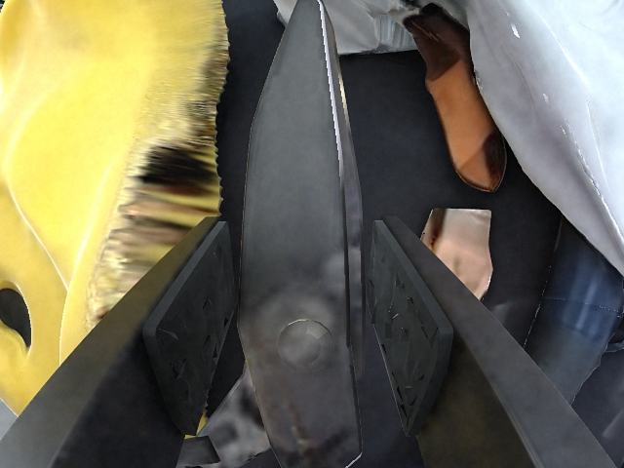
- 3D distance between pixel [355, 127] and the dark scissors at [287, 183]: 21.9 centimeters
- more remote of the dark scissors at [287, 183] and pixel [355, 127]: pixel [355, 127]
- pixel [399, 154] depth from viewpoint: 26.9 centimeters
